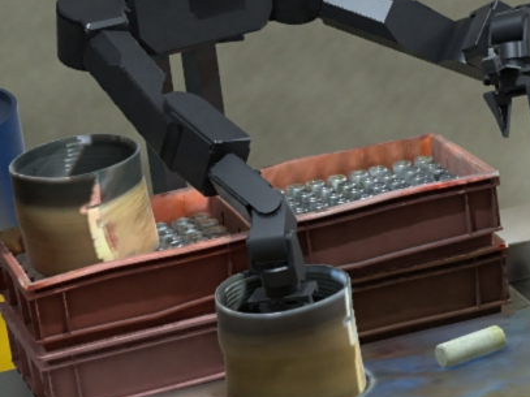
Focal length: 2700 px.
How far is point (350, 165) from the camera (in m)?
4.733
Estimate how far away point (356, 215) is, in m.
4.450
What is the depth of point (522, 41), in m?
4.438
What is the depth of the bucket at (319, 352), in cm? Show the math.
Actual size ≈ 21.7 cm
Edge pixels: (221, 350), (356, 333)
Size in the image = √((356 − 221)² + (350 − 333)²) = 136 px
Depth = focal length × actual size ÷ size in the image = 2700 × 21.7 ÷ 136 = 430.8 cm
